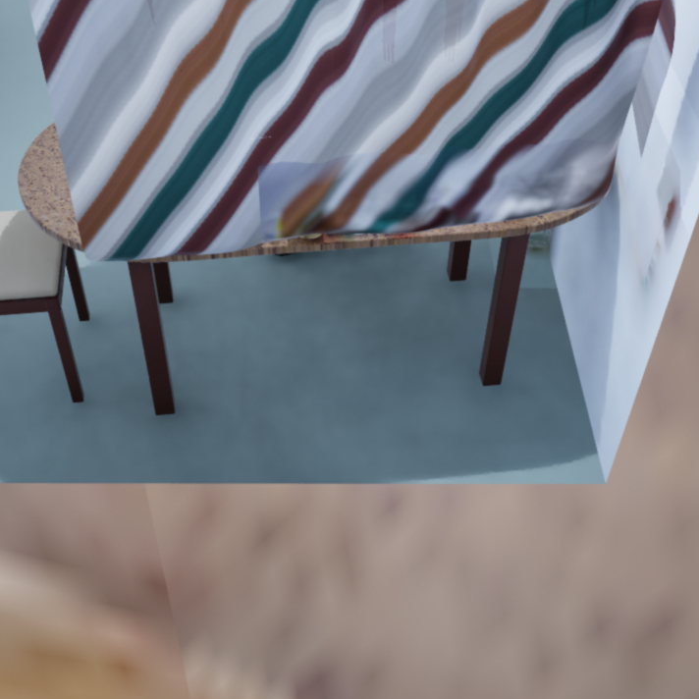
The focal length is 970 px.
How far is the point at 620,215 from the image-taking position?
8.949 ft

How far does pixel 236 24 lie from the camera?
2.025 metres

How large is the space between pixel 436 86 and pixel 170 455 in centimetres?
137.2

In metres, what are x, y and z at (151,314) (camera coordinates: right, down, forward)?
(-0.552, -0.097, 2.715)

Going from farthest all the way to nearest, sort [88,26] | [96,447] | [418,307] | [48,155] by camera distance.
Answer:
[418,307], [96,447], [48,155], [88,26]

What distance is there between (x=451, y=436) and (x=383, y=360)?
14.74 inches

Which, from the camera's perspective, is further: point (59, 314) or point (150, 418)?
point (150, 418)

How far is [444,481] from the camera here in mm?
2865

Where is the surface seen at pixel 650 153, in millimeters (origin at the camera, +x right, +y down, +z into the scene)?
(767, -499, 2481)

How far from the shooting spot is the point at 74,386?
2.993 meters

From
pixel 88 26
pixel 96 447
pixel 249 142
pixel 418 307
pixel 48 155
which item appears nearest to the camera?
pixel 88 26

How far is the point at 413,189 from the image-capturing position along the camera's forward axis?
2.368 metres

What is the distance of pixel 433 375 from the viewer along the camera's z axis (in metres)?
3.162

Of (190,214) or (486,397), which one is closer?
(190,214)

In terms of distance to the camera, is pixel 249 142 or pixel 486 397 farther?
pixel 486 397

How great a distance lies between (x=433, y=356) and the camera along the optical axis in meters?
3.221

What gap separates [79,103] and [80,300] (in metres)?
1.256

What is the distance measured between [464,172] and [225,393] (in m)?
1.145

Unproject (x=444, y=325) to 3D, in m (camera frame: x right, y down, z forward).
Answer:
(0.324, -0.082, 3.327)

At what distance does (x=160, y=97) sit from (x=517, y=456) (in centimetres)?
151.7

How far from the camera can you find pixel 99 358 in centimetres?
318.3

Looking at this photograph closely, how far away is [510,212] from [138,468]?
1.311 m

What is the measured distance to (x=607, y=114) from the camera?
7.513ft
